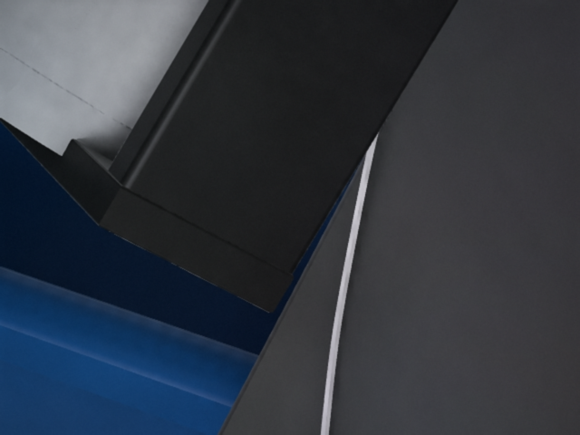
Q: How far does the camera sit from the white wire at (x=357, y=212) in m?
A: 0.421
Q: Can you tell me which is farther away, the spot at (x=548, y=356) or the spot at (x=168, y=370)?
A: spot at (x=168, y=370)
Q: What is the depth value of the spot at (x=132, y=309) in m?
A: 0.707
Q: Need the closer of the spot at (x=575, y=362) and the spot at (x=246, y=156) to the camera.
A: spot at (x=246, y=156)
